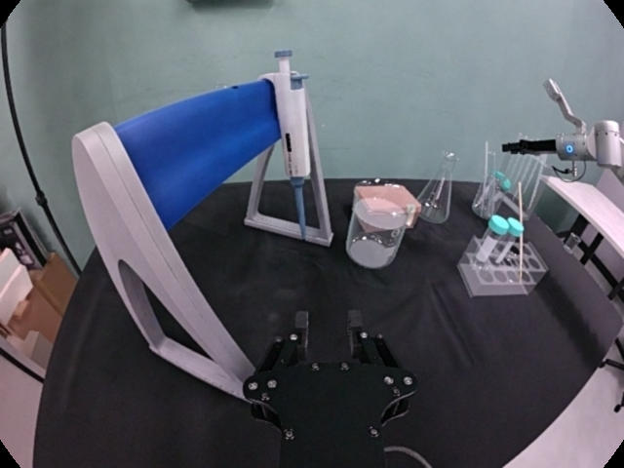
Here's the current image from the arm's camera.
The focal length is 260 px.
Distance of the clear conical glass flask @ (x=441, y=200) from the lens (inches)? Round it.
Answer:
19
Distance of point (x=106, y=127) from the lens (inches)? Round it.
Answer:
3
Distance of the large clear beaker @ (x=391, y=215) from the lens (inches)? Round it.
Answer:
13
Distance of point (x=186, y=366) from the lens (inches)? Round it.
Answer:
9
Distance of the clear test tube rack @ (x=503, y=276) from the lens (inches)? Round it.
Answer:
15
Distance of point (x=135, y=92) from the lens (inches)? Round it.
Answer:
23
